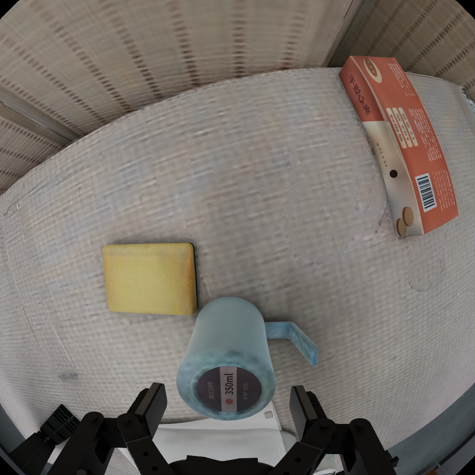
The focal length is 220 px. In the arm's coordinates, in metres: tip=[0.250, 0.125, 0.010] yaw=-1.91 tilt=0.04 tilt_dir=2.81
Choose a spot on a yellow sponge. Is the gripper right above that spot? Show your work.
Yellow sponge: at (127, 290)
Going straight down, the gripper lands at: (231, 333)
Error right in the picture ≈ -0.104 m
Error up in the picture ≈ 0.054 m
Picture right, in the arm's axes = (cos(yaw), sin(yaw)) = (cos(-1.91), sin(-1.91)) = (-0.333, -0.943)
Picture up, in the arm's axes = (-sin(yaw), cos(yaw)) = (0.943, -0.333)
Move = error right × picture right + error up × picture up = -0.104 × (-0.333, -0.943) + 0.054 × (0.943, -0.333) = (0.086, 0.080) m
New position = tip + move = (0.250, 0.125) + (0.086, 0.080) = (0.336, 0.205) m
Length of the move = √(0.086² + 0.080²) = 0.117 m
Lined up (within 0.02 m)? 0.117 ≥ 0.02, so no
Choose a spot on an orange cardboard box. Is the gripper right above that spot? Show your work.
Orange cardboard box: at (370, 78)
Going straight down, the gripper lands at: (231, 333)
Error right in the picture ≈ 0.164 m
Error up in the picture ≈ 0.292 m
Picture right, in the arm's axes = (cos(yaw), sin(yaw)) = (cos(-1.91), sin(-1.91)) = (-0.333, -0.943)
Picture up, in the arm's axes = (-sin(yaw), cos(yaw)) = (0.943, -0.333)
Move = error right × picture right + error up × picture up = 0.164 × (-0.333, -0.943) + 0.292 × (0.943, -0.333) = (0.221, -0.252) m
New position = tip + move = (0.250, 0.125) + (0.221, -0.252) = (0.471, -0.127) m
Length of the move = √(0.221² + (-0.252)²) = 0.335 m
Lined up (within 0.02 m)? 0.335 ≥ 0.02, so no
